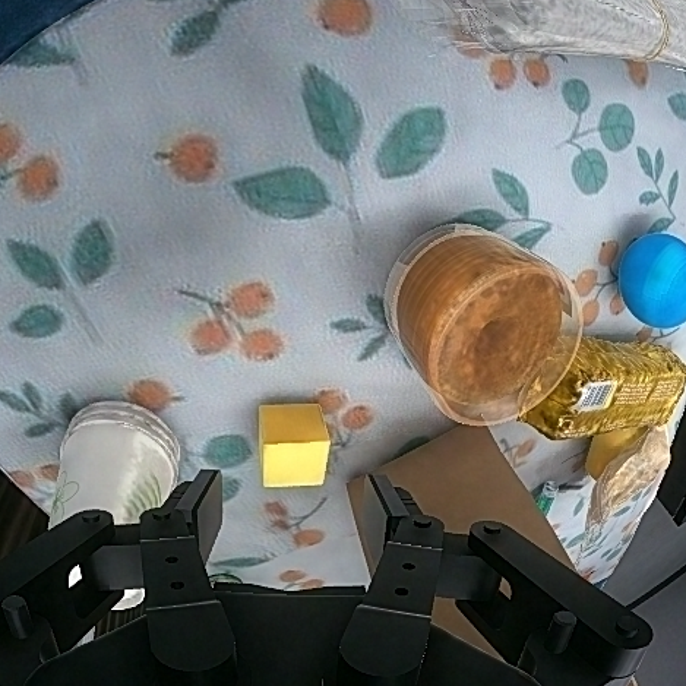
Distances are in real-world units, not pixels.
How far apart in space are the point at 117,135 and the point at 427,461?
26.1 cm

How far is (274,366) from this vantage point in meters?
0.23

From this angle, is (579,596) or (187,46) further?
(187,46)

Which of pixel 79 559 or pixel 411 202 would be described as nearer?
pixel 79 559

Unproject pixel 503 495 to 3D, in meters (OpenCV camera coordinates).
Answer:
(0.099, 0.089, 0.235)

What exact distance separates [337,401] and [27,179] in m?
0.21

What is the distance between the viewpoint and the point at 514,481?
23.8 cm

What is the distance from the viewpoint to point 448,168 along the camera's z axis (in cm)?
19.9

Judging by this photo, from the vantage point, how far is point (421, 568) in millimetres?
74

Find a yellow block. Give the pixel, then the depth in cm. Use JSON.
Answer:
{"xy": [287, 454], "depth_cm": 22.0}

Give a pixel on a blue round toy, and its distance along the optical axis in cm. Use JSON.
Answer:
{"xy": [661, 290], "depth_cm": 20.8}

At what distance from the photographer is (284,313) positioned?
219 millimetres

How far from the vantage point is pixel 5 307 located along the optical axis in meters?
0.18

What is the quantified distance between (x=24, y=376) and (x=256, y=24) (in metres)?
0.22

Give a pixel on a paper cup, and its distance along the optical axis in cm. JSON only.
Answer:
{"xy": [116, 414], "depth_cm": 21.1}

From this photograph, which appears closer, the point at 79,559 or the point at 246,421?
the point at 79,559

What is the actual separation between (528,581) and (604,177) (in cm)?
24.3

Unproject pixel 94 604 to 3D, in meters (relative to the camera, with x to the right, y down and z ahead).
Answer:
(-0.061, 0.064, 0.079)

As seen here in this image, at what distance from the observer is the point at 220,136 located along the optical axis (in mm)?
169

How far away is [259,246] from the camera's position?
199 millimetres
